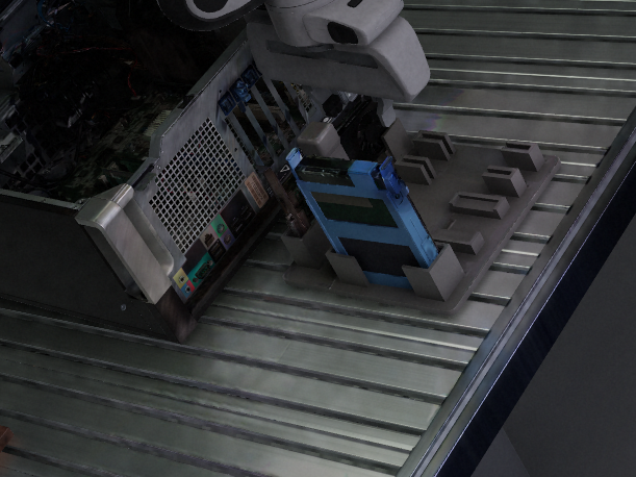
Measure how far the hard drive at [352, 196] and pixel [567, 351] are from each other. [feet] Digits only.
3.3

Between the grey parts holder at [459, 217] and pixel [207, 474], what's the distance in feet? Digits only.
1.2

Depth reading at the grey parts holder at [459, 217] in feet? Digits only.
6.1

